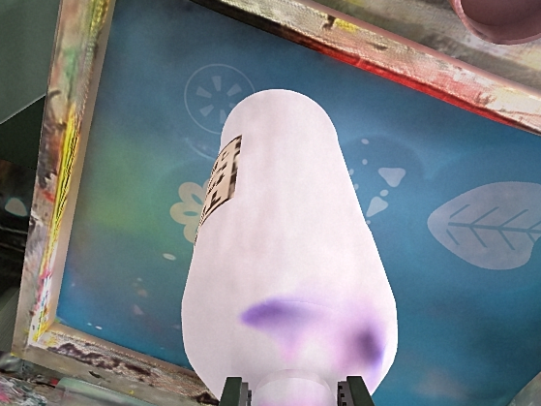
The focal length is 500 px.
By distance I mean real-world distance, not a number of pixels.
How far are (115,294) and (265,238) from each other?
39.3 centimetres

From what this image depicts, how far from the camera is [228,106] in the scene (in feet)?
1.331

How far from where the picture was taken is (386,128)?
1.314ft

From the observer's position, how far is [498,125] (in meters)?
0.389

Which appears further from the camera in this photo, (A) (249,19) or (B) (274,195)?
(A) (249,19)

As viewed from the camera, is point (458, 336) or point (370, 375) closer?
point (370, 375)

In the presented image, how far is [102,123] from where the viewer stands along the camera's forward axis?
0.426 metres

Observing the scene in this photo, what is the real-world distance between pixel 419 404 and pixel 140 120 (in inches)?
16.57

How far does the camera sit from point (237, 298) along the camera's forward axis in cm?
16.4

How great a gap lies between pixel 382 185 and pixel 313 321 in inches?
11.20

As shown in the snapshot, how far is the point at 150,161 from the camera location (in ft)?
1.443

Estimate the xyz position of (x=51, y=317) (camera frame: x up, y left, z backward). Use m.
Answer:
(-0.122, 0.235, -0.545)

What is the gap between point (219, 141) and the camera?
1.388 ft

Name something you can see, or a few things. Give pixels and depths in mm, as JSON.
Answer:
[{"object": "white plastic bottle", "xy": [319, 318], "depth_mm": 160}]

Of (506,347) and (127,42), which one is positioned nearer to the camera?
(127,42)

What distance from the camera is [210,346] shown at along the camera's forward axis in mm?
168

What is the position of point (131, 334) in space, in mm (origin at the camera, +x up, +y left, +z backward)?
(-143, 152, -553)

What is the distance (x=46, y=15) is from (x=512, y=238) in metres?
0.522
